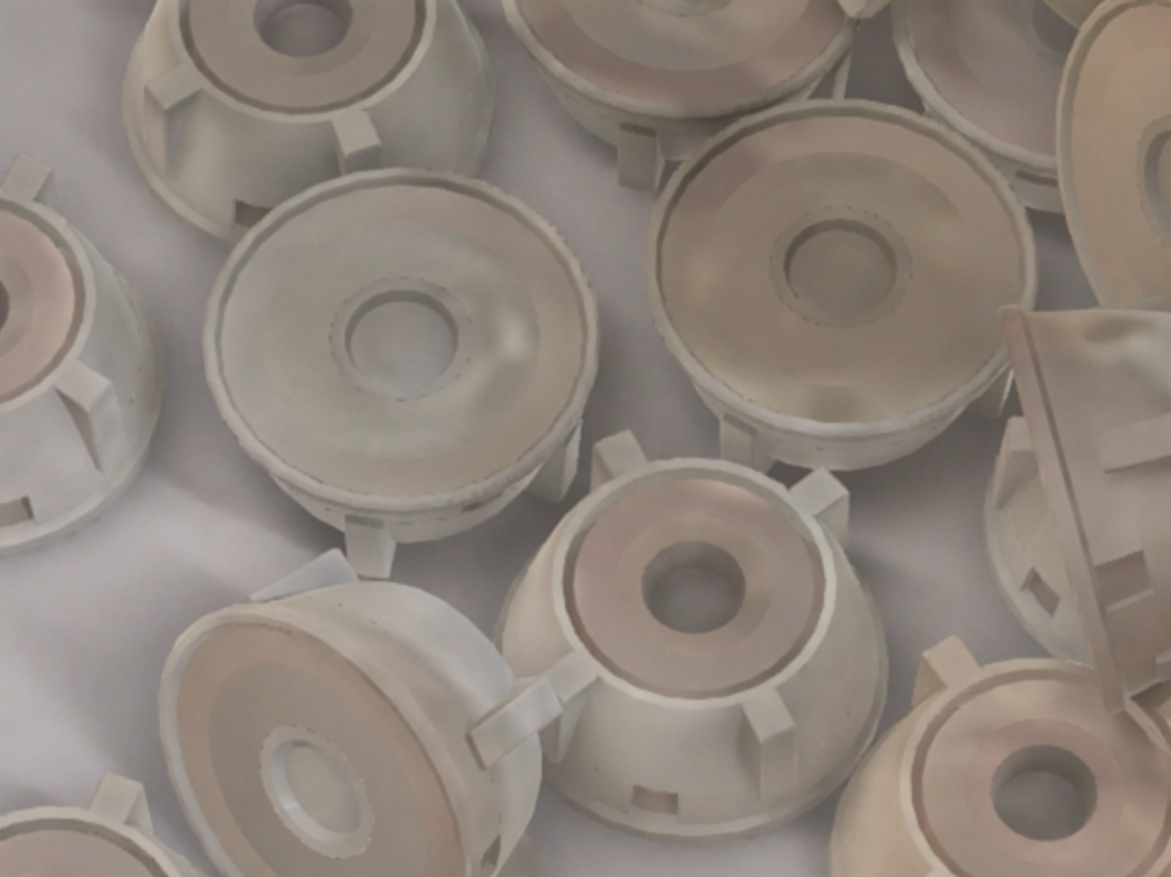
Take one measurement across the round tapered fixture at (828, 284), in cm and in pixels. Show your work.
Physical span ≈ 3.9 cm
Edges: (668, 352), (1022, 203)
Span in pixels = √((1022 - 668)² + (352 - 203)²) = 384 px
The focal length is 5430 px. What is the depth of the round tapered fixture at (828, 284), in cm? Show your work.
Depth = focal length · physical span / span in pixels = 5430 · 3.9 / 384 = 55.1 cm
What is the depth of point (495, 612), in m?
0.53
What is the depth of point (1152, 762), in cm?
50.5
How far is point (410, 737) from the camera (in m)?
0.49
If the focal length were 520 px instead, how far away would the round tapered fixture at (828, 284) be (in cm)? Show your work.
Depth = focal length · physical span / span in pixels = 520 · 3.9 / 384 = 5.3 cm
